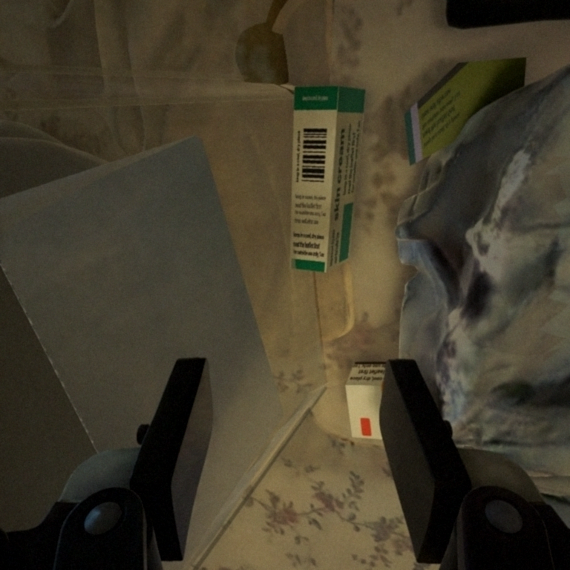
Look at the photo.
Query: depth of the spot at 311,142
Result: 22.9 cm.
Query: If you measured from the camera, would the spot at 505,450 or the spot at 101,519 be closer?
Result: The spot at 101,519.
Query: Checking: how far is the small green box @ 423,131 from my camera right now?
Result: 20.8 cm.
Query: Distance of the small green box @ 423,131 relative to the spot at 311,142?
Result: 5.8 cm.
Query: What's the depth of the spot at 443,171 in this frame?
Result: 21.8 cm.
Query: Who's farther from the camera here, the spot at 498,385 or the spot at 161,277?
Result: The spot at 498,385.
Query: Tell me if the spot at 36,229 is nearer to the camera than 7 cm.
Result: Nope.
